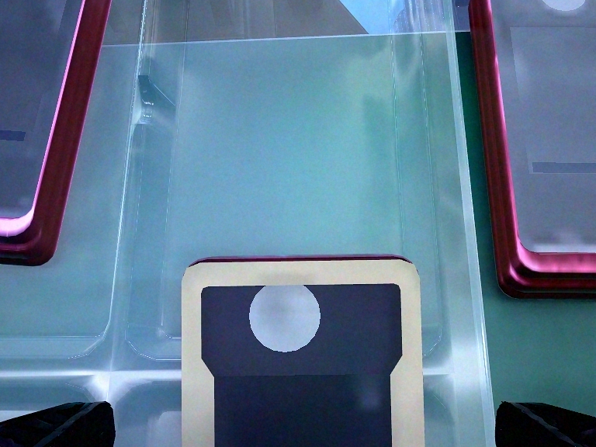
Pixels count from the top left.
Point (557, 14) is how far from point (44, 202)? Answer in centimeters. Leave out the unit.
16.3

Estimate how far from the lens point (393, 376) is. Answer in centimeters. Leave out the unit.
10.3

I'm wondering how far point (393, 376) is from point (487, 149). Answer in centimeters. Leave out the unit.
8.3

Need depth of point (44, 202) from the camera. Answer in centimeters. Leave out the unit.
13.7

